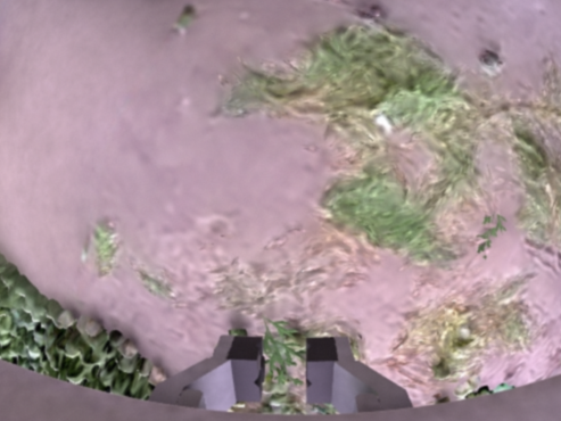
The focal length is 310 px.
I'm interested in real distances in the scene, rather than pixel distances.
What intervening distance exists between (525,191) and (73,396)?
8.86 inches

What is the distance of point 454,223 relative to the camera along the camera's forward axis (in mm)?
155

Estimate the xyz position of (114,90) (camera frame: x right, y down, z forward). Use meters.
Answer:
(-0.100, -0.073, 0.162)

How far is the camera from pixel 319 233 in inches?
6.46

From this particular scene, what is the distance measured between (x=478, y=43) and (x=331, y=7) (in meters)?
0.09

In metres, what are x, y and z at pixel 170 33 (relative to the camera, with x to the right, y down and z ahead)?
(-0.064, -0.102, 0.155)

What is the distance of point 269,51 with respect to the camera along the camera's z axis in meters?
0.15

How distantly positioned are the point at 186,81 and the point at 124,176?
6.5 cm

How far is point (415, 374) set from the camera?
17.2cm

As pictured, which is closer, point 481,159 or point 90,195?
point 481,159

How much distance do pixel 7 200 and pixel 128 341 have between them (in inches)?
5.75

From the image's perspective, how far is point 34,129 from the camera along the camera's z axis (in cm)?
17.0

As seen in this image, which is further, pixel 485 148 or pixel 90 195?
pixel 90 195

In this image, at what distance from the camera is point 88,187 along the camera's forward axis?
172 millimetres

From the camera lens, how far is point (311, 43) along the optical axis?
0.15 metres

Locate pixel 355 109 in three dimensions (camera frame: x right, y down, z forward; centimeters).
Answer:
(3.8, -5.2, 15.4)

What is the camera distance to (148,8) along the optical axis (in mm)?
153

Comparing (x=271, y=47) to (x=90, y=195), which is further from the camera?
(x=90, y=195)

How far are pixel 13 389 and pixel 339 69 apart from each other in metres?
0.18

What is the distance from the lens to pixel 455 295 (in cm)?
16.2

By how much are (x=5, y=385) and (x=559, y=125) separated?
0.28 meters
